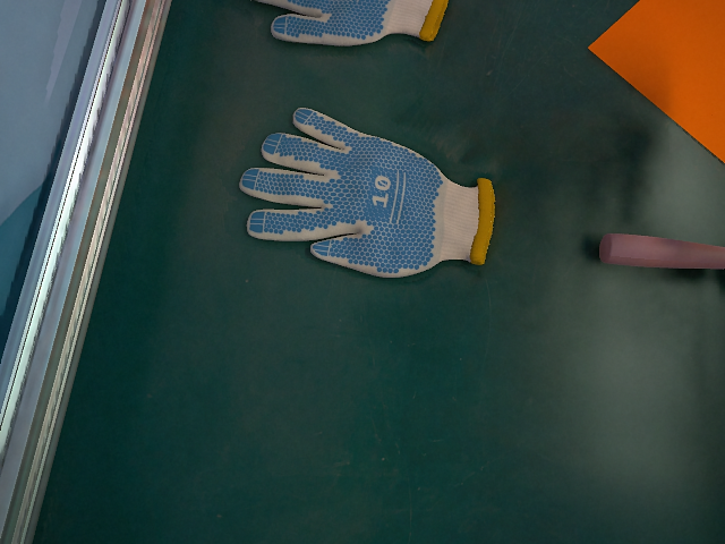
**Question:** Quick one: depth of pixel (x=51, y=169)? Answer in cm.
**Answer:** 31.5 cm.

**Question:** For the log: distance between pixel (x=51, y=169) and pixel (x=154, y=383)? Answer in cm.
**Answer:** 17.8 cm.

**Question:** Measure how far pixel (x=204, y=244) and pixel (x=201, y=152) are from each other. Answer in cm.
**Answer:** 8.6 cm.

**Question:** Give the depth of pixel (x=179, y=432) relative to the camera. Answer in cm.
**Answer:** 34.0 cm.

**Question:** If I'm looking through this camera, how far away is pixel (x=621, y=340)? Answer in cm.
**Answer:** 35.2 cm.

